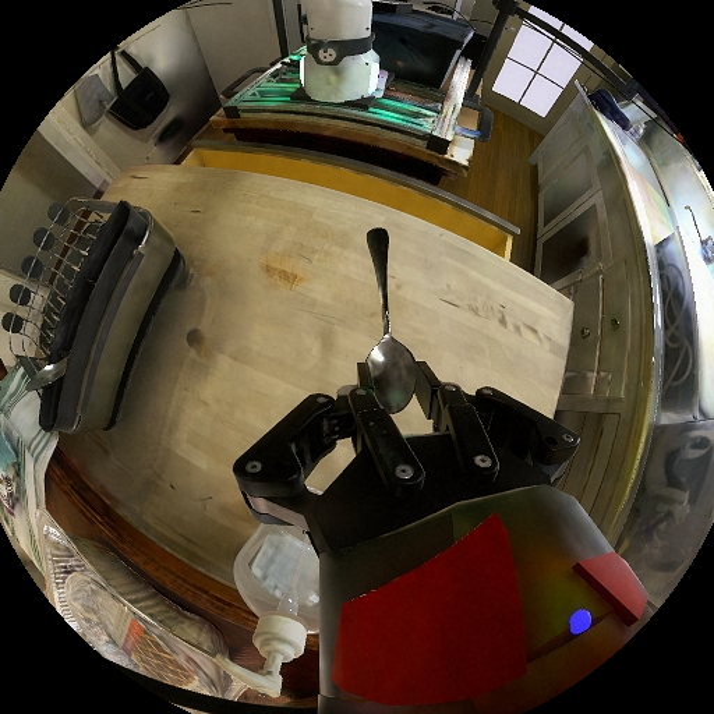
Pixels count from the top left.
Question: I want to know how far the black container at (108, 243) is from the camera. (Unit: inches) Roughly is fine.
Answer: 8 inches

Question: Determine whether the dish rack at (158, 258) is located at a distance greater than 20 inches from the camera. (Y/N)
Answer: N

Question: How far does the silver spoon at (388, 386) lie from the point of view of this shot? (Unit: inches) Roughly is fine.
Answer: 7 inches

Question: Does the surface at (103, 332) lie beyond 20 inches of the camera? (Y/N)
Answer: N

